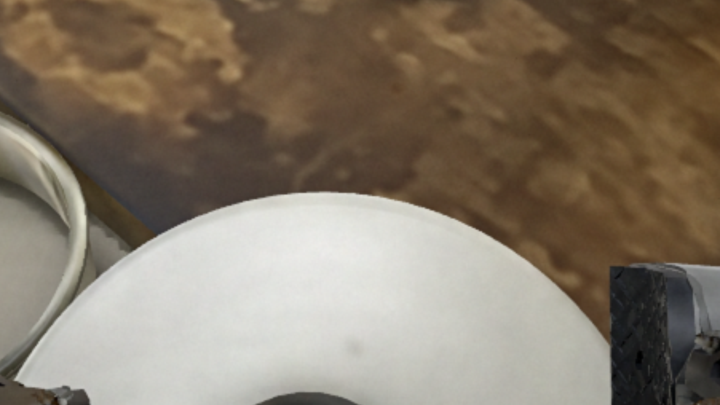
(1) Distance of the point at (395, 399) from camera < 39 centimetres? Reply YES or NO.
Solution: YES
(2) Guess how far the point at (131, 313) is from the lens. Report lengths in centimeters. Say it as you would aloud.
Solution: Eighteen centimetres
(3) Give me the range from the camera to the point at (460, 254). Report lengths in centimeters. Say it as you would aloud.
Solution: Eighteen centimetres
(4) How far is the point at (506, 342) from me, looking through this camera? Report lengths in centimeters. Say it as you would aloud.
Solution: Eighteen centimetres
